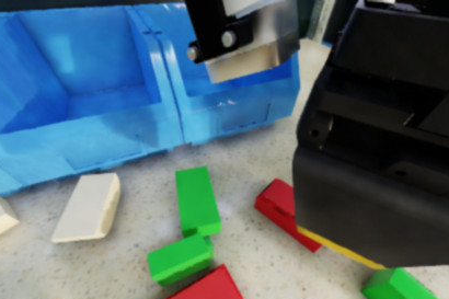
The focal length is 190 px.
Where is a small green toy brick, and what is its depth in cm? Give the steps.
Location: (176, 256)
Edge pixels: (150, 272), (213, 246)
Size in pixels = √((213 − 150)² + (272 − 246)²) = 68 px
Real size ≈ 4.3 cm
Depth = focal length × real size / size in pixels = 190 × 4.3 / 68 = 12.0 cm
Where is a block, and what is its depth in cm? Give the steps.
Location: (95, 206)
Edge pixels: (77, 239), (109, 173)
Size in pixels = √((109 − 77)² + (239 − 173)²) = 73 px
Real size ≈ 6.5 cm
Depth = focal length × real size / size in pixels = 190 × 6.5 / 73 = 16.9 cm
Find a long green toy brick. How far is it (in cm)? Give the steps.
Location: (203, 221)
Edge pixels: (178, 205), (215, 199)
Size in pixels = √((215 − 178)² + (205 − 199)²) = 37 px
Real size ≈ 3.2 cm
Depth = focal length × real size / size in pixels = 190 × 3.2 / 37 = 16.4 cm
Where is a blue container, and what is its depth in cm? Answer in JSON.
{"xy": [25, 91], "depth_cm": 20.3}
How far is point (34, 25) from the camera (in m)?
0.254
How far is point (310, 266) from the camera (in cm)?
15.3
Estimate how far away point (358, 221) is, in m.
0.064
